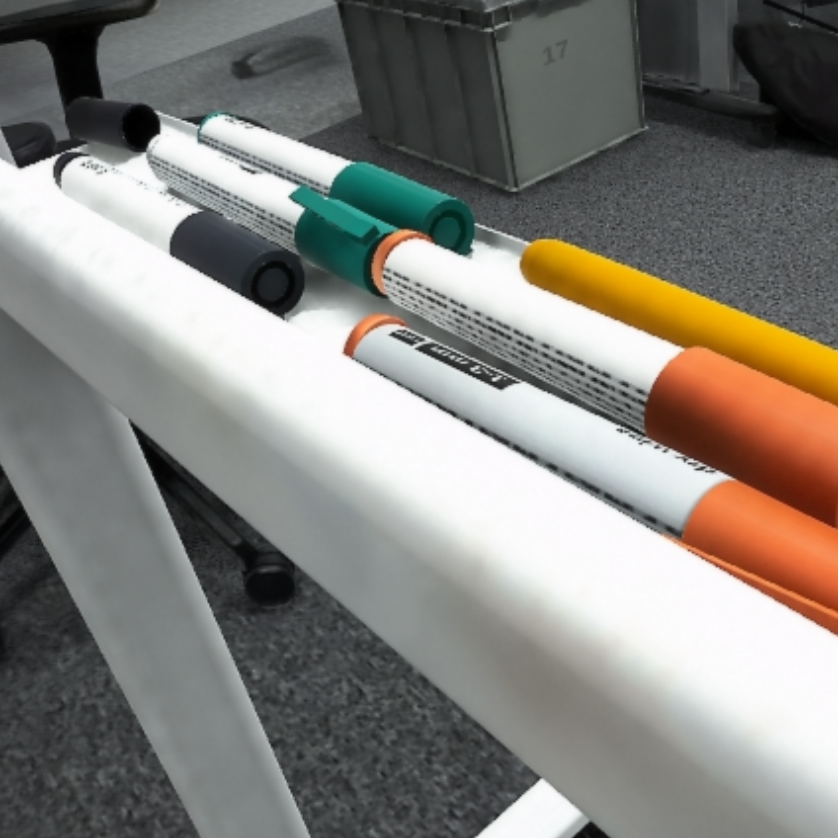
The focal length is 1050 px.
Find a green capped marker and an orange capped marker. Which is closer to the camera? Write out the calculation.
Green capped marker: pixel (230, 190), depth ≈ 31.3 cm
Orange capped marker: pixel (591, 344), depth ≈ 20.5 cm
Compare the depths: 20.5 < 31.3
Closer to the camera: orange capped marker
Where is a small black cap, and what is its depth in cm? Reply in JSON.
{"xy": [97, 115], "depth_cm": 39.9}
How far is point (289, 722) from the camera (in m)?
1.148
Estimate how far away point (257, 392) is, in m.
0.206
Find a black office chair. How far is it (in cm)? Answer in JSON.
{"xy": [66, 26], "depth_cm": 141.2}
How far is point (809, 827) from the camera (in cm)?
11.9
